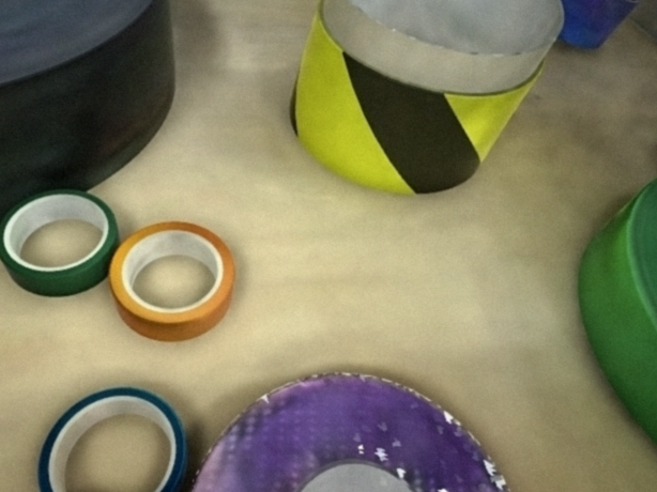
A grasp on the small orange tape at 213,312 requires a jaw opening of about 3 centimetres.
The small blue tape at 61,432 is at a depth of 12 centimetres.
